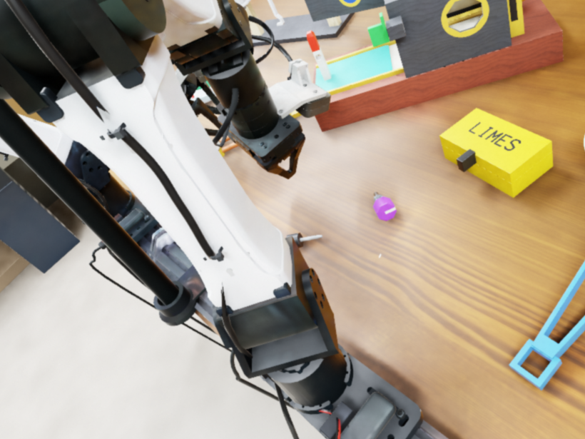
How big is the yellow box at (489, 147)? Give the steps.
True size ≈ 12.5 cm
Endpoints: (450, 127), (542, 174)
Size in pixels = sqrt((542 - 450)^2 + (174 - 127)^2) = 103 px
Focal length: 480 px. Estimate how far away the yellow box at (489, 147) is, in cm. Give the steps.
Distance = focal length * true size / size in pixels = 480 * 12.5 / 103 = 58.3 cm
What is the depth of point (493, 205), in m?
0.563
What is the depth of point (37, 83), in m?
0.239
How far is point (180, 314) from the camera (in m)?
0.599
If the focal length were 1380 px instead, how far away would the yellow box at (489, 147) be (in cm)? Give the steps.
Distance = focal length * true size / size in pixels = 1380 * 12.5 / 103 = 167.5 cm
